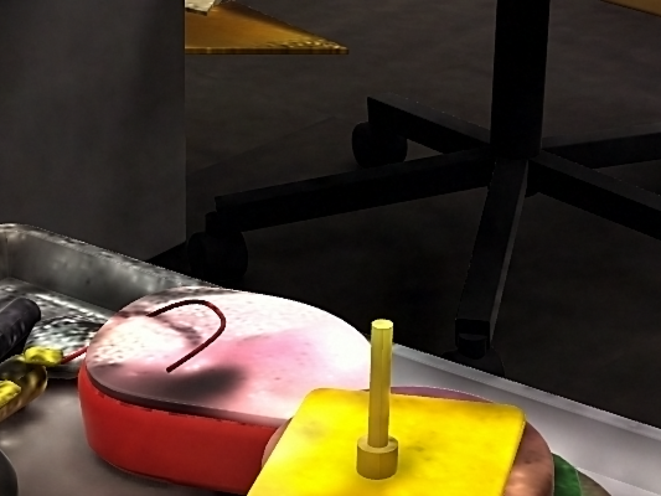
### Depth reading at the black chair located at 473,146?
8.4 feet

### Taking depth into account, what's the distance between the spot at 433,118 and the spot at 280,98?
1.3 feet

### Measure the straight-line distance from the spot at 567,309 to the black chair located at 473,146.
0.7 feet

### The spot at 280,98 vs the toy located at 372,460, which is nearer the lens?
The toy located at 372,460

